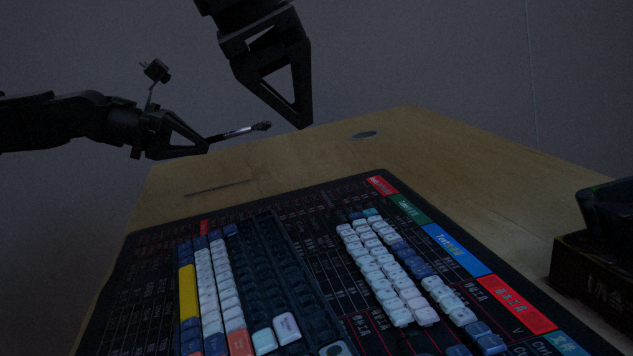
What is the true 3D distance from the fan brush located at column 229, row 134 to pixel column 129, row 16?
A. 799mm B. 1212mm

A

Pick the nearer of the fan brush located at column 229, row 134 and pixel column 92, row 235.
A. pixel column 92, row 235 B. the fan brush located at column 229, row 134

B

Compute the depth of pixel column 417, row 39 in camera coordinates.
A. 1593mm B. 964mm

A

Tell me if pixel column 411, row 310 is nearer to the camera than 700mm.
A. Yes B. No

A

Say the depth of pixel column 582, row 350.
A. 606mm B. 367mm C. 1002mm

B

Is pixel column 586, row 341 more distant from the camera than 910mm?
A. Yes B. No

B

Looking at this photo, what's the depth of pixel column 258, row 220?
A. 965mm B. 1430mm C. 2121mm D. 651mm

D

